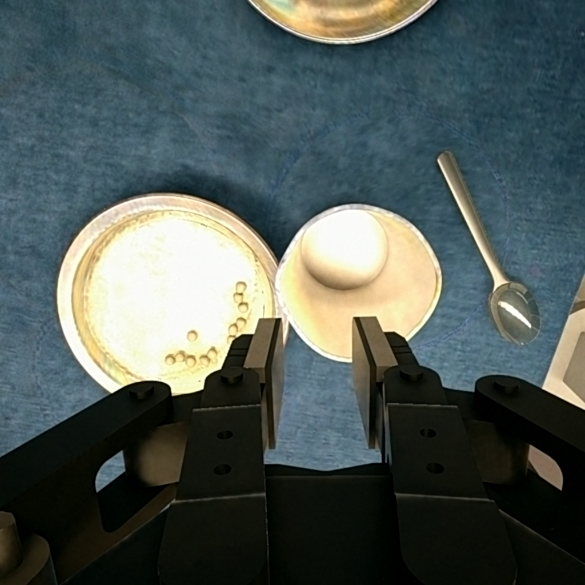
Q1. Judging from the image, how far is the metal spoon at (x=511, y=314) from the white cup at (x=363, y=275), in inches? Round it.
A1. about 4 inches

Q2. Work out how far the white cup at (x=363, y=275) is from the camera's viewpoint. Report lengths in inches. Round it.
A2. about 13 inches

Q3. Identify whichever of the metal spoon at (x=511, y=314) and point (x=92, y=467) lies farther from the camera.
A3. the metal spoon at (x=511, y=314)

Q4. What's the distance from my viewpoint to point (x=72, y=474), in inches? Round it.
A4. about 3 inches

